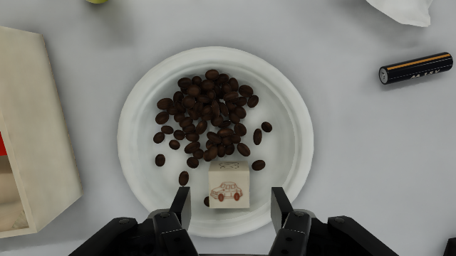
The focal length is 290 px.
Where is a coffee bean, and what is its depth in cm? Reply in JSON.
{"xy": [164, 103], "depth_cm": 22.4}
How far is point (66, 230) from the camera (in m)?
0.255
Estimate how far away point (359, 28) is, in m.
0.223
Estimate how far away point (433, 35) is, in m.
0.224
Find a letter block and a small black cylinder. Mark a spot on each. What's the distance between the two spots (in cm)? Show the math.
Letter block: pixel (230, 184), depth ≈ 21.3 cm
Small black cylinder: pixel (390, 73), depth ≈ 21.5 cm
Offset across the image ≈ 14.4 cm
Depth offset = 21.5 - 21.3 = 0.2 cm
Total distance = sqrt(offset across the image^2 + depth offset^2) = sqrt(14.4^2 + 0.2^2) = 14.4 cm
